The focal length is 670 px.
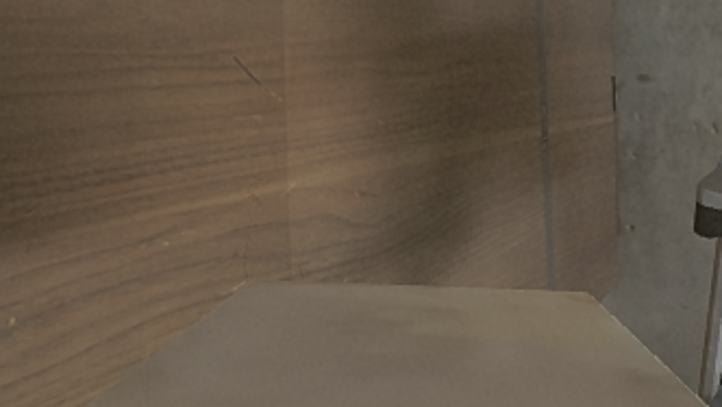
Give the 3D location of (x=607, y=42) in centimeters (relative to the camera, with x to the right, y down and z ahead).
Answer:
(30.4, -19.6, 78.9)

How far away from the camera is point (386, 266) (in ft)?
1.46

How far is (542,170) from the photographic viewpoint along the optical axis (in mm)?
645

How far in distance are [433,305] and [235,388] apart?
0.04 m

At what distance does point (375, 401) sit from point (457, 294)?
0.04 metres

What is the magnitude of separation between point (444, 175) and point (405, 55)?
98mm

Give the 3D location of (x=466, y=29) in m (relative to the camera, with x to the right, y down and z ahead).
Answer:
(0.085, -0.137, 0.518)

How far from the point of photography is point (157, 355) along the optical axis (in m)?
0.07

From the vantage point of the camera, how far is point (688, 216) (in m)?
0.78

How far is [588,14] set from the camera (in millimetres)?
733

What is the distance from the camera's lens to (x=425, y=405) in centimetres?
5.7

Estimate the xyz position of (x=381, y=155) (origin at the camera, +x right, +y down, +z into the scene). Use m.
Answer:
(0.016, -0.032, 0.436)

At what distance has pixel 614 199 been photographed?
828 mm

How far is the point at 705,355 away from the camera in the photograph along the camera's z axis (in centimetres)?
24.7

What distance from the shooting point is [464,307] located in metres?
0.09

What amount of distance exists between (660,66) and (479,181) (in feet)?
1.24
